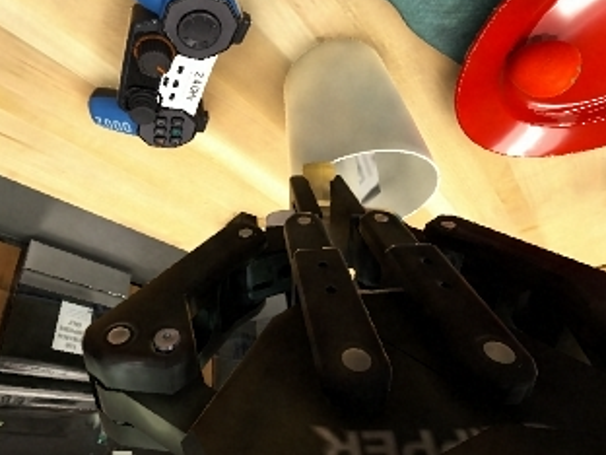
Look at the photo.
- Identify whether the end effector should move up or down in the wrist image to point at the small red ball.
- Up.
- After a 270 millimeters push forward along its pointing axis, is the end effector still shy of the small red ball? (Y/N)
- N.
- Does aligning the hand with the small red ball involve moving right? (Y/N)
- Y.
